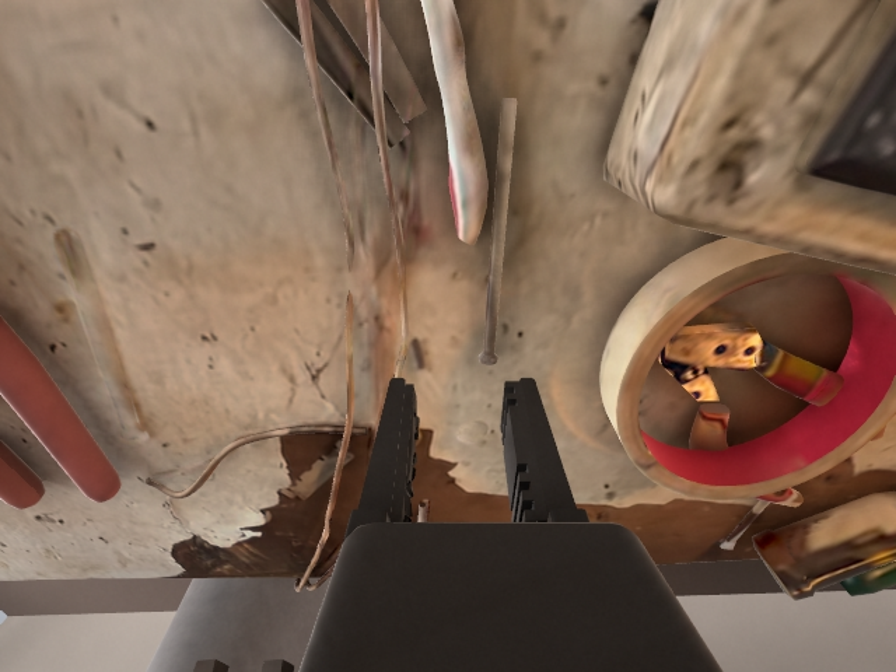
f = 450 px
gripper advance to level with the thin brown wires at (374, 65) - 1.5 inches
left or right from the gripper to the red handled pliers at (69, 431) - Left
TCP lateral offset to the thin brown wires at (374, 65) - Left 0.8 inches
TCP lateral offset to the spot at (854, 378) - Right 5.3 inches
